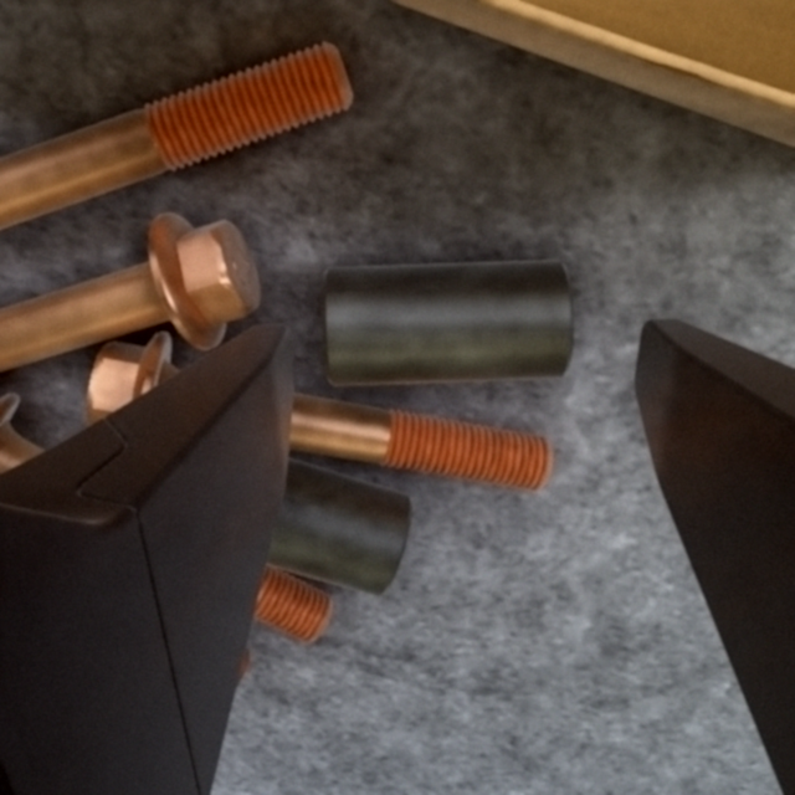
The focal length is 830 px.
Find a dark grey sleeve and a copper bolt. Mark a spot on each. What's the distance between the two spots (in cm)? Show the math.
Dark grey sleeve: pixel (425, 308), depth ≈ 11.8 cm
Copper bolt: pixel (31, 174), depth ≈ 11.5 cm
Difference in the image plane ≈ 5.7 cm
Depth difference = 11.8 − 11.5 = 0.3 cm
Total distance = √(difference in the image plane² + depth difference²) = √(5.7² + 0.3²) = 5.7 cm
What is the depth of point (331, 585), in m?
0.157
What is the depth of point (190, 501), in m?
0.071
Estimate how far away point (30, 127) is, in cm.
12.5
